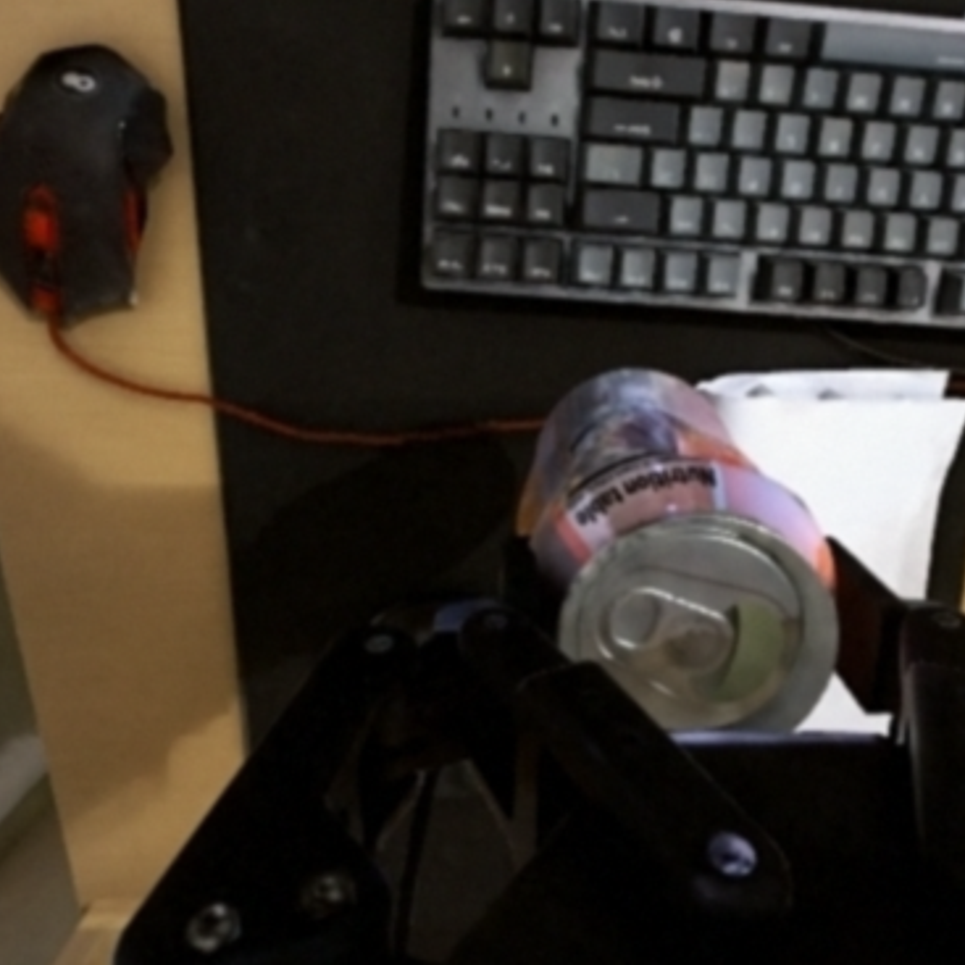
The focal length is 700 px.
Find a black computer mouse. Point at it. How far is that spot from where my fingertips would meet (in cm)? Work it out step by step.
Where the fingertips would meet: pixel (665, 563), depth ≈ 16.9 cm
Black computer mouse: pixel (69, 227), depth ≈ 30.4 cm
Ahead = object depth − fingertip depth = 30.4 − 16.9 = 13.5 cm
Right of the fingertips ≈ -23.6 cm
Down from the fingertips ≈ -11.8 cm
Straight-line distance = √(ahead² + right² + down²) = √(13.5² + (-23.6)² + (-11.8)²) = 29.6 cm
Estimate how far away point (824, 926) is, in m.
0.067
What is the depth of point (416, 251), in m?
0.338
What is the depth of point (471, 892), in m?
0.412
